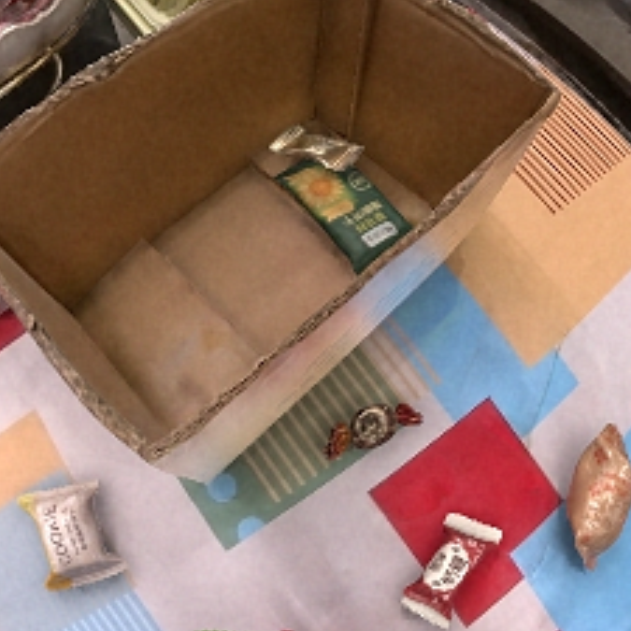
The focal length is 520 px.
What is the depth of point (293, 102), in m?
0.323
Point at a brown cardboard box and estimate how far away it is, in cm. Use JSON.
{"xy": [256, 301], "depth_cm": 31.5}
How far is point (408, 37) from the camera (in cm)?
23.7
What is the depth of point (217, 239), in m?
0.329
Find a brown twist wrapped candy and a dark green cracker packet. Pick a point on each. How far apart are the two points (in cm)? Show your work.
Brown twist wrapped candy: at (385, 422), depth ≈ 28.5 cm
Dark green cracker packet: at (354, 194), depth ≈ 31.7 cm
Difference across the image ≈ 14.0 cm
Depth difference = 31.7 − 28.5 = 3.2 cm
Straight-line distance = √(difference across the image² + depth difference²) = √(14.0² + 3.2²) = 14.4 cm
